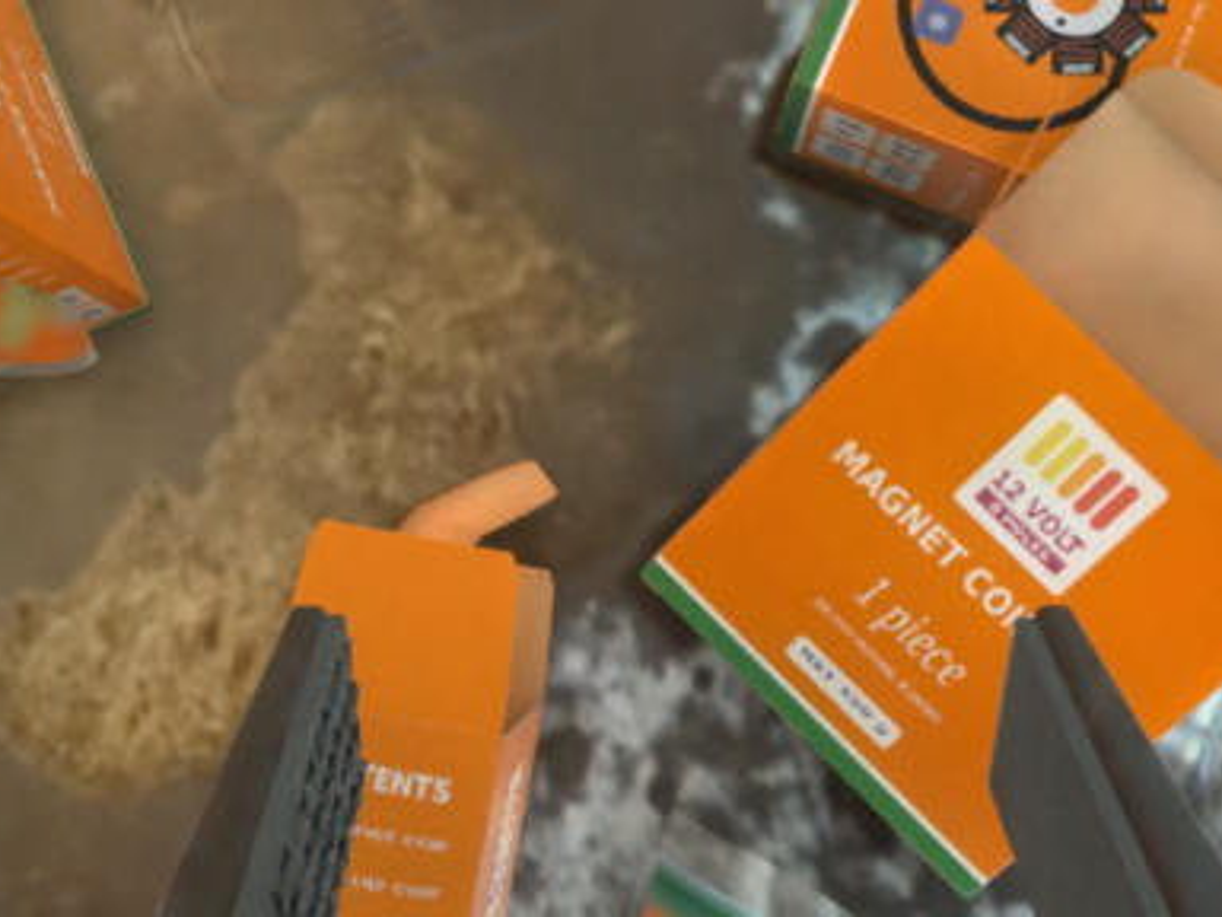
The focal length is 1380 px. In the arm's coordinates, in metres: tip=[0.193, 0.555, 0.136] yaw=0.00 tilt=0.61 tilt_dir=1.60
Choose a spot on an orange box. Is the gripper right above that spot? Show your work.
Orange box: pixel (1048, 402)
Going straight down, the gripper lands at: (659, 646)
Offset right in the image ≈ 0.081 m
Offset up in the image ≈ 0.053 m
Image right, in the arm's axes = (cos(yaw), sin(yaw)) = (cos(0.00), sin(0.00)) = (1.000, 0.000)
Image up, in the arm's axes = (-sin(yaw), cos(yaw)) = (0.000, 1.000)
Move = offset right × image right + offset up × image up = 0.081 × (1.000, 0.000) + 0.053 × (0.000, 1.000) = (0.081, 0.053) m
Goal = tip + move = (0.193, 0.555) + (0.081, 0.053) = (0.274, 0.608) m
Distance to move = √(0.081² + 0.053²) = 0.097 m
Lined up (within 0.02 m)? 0.097 ≥ 0.02, so no
